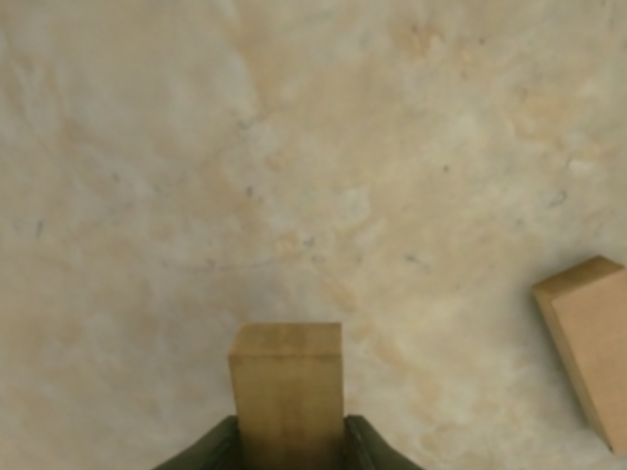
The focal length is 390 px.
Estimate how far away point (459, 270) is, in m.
0.148
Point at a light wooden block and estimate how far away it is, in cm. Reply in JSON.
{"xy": [288, 465], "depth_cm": 9.8}
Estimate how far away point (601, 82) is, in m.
0.123
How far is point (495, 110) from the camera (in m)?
0.128
